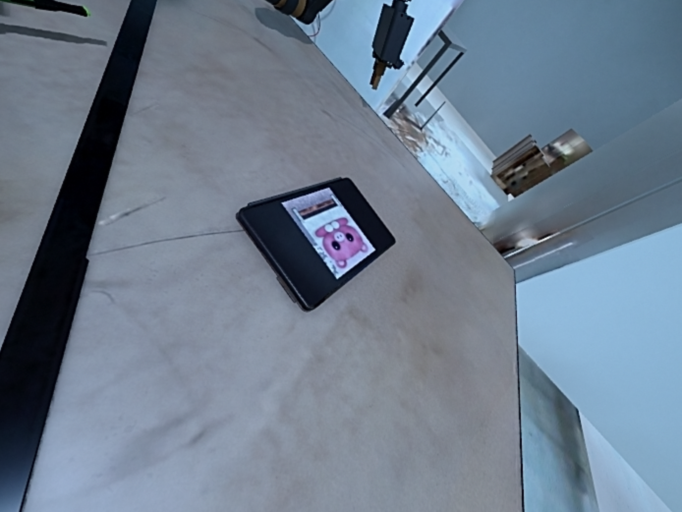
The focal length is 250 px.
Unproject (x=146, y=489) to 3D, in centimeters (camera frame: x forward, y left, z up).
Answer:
(20.7, 14.6, -17.7)

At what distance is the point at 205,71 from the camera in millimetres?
448

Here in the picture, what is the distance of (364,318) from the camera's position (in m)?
0.40

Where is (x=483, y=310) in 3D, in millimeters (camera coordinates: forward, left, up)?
(606, -350, -130)

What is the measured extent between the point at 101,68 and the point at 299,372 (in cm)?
46.8

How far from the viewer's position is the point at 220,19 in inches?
21.47

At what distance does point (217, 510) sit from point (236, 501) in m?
0.01

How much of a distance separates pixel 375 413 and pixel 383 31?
0.76m

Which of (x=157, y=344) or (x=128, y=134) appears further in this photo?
(x=128, y=134)

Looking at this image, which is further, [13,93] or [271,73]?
[271,73]

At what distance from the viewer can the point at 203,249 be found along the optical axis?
1.018ft

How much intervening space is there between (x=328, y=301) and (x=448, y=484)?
29.5cm

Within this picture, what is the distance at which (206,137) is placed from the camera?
1.266 ft

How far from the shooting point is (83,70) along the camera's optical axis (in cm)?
32.8

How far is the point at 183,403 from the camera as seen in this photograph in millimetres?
240

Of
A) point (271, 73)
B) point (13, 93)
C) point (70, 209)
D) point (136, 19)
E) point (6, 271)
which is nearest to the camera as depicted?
point (6, 271)

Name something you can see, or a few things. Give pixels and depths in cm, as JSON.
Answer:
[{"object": "black tablet", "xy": [349, 233], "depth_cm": 43.8}]

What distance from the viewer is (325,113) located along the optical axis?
2.011ft
